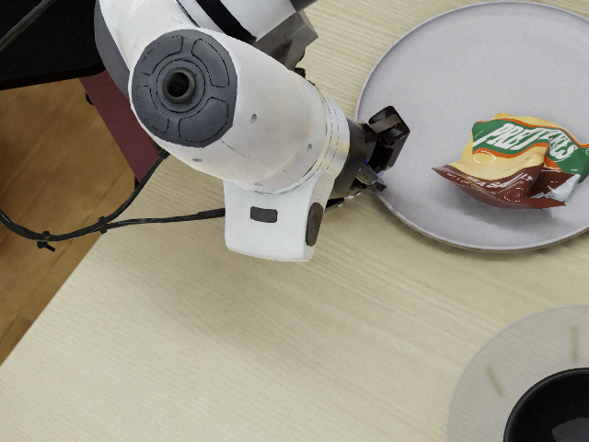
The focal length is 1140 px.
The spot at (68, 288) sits 1029 millimeters from the camera.
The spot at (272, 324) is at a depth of 972 millimeters.
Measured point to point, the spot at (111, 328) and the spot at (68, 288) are 62 millimeters apart.
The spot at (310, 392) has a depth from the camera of 933 millimeters.
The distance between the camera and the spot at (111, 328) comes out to 999 millimeters.
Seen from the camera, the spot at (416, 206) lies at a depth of 995 millimeters.
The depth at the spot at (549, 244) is 944 millimeters.
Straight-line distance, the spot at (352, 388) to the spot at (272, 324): 91 millimeters.
